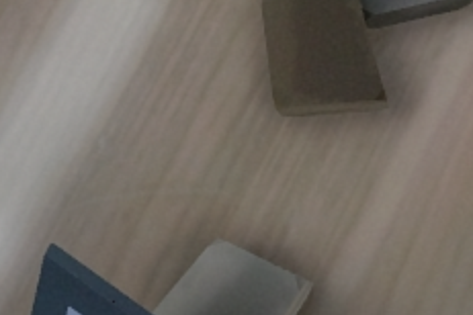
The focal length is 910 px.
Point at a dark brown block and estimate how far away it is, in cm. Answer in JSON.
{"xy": [308, 74], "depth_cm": 38.4}
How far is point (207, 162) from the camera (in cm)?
40.6
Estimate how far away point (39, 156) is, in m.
0.418
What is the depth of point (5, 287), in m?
0.402
